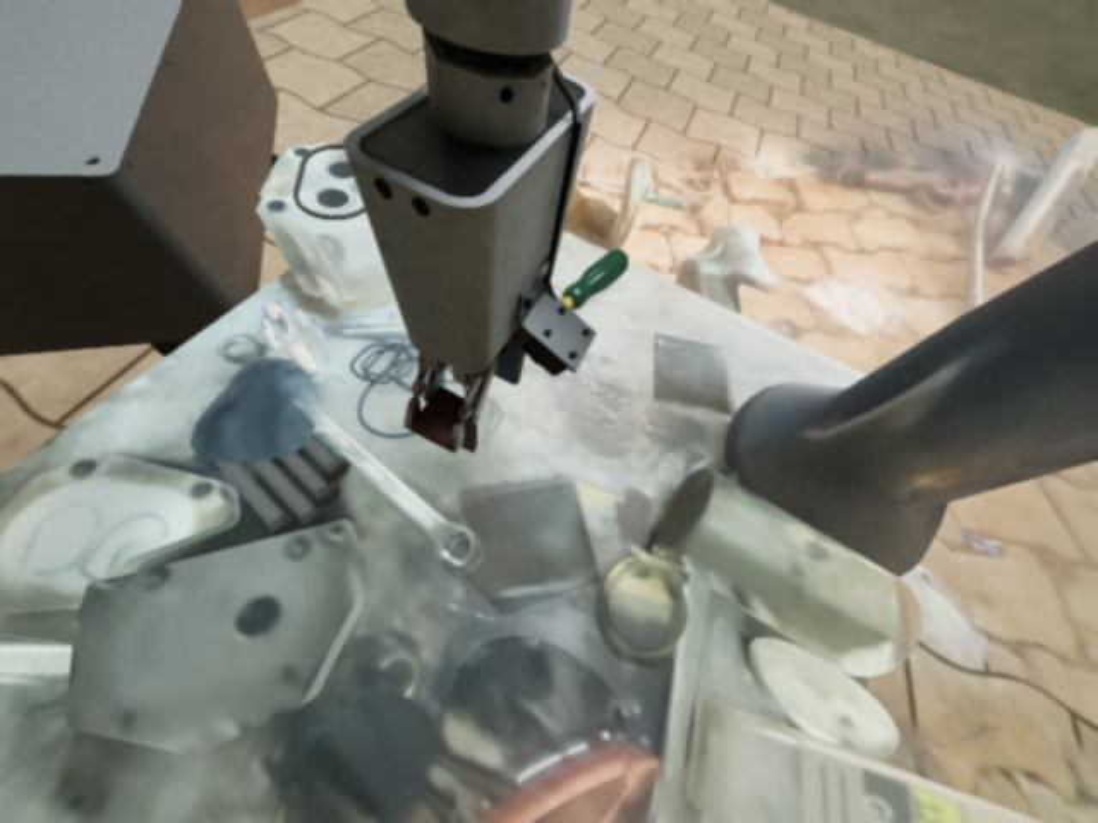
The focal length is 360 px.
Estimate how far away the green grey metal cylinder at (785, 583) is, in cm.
23.3
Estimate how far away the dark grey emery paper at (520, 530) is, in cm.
25.2
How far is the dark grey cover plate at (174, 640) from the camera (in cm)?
19.1
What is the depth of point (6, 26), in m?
0.341
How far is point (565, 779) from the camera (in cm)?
21.2
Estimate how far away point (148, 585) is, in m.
0.202
